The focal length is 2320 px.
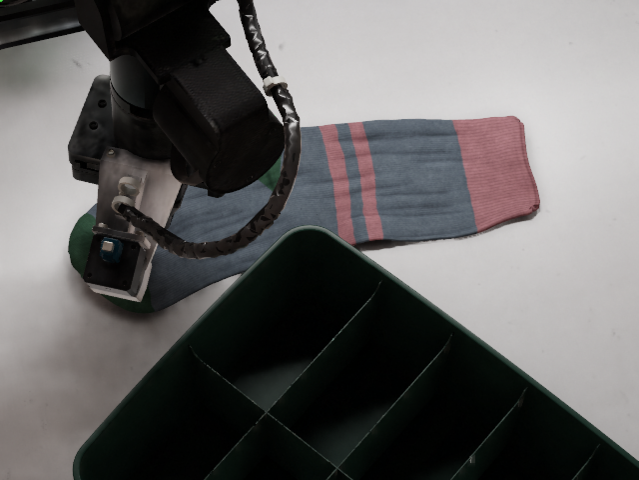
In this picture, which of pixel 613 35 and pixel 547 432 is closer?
pixel 547 432

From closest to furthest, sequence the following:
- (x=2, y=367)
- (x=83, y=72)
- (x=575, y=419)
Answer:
(x=575, y=419), (x=2, y=367), (x=83, y=72)

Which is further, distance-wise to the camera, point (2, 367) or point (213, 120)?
point (2, 367)

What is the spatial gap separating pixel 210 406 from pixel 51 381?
10.7 cm

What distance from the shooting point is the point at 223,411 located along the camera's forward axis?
1.49m

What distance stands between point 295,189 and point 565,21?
9.38 inches

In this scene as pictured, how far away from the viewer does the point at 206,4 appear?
4.429 ft

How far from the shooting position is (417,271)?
1.56m

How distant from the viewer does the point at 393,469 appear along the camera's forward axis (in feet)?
4.91

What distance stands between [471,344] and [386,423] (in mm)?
73

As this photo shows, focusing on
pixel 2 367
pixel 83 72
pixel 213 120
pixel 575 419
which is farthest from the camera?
pixel 83 72

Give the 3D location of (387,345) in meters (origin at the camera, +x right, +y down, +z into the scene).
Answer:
(0.045, 0.069, 1.525)

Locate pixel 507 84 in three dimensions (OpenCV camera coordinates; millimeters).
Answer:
(132, -109, 1630)

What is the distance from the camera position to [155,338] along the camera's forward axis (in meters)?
1.53

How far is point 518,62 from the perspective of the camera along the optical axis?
1638 mm

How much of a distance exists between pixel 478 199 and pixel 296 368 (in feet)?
0.58

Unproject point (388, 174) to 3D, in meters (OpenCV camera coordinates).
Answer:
(0.048, -0.045, 1.592)

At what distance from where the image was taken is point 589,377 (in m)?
1.53

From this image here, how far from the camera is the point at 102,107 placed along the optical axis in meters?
1.46

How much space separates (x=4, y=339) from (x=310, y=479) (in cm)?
22.7

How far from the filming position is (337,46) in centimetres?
164.0

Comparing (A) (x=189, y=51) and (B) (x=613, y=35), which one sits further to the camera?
(B) (x=613, y=35)

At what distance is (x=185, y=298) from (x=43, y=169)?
13.8 cm
